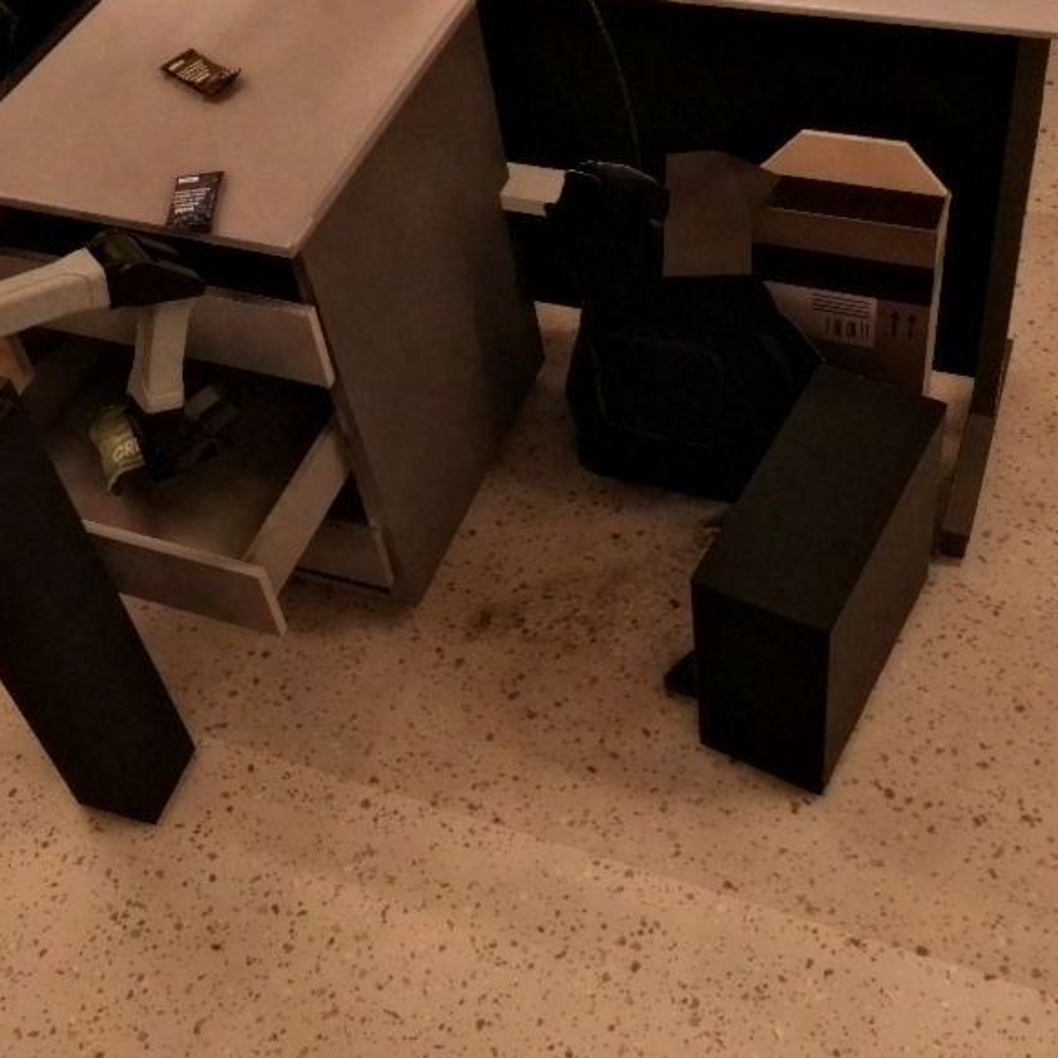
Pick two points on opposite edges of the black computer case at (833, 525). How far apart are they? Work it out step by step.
Actual size ≈ 60.6 cm
Opposite edges: (724, 753), (900, 388)
Apparent size = sqrt((900 - 724)^2 + (753 - 388)^2) = 405 px
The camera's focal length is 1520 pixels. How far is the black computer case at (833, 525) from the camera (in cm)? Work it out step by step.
Depth = focal length * actual size / apparent size = 1520 * 60.6 / 405 = 227.4 cm
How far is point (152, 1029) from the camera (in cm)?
213.9
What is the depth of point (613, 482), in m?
2.74
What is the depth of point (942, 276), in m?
2.45
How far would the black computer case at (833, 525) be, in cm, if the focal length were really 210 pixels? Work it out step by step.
Depth = focal length * actual size / apparent size = 210 * 60.6 / 405 = 31.4 cm
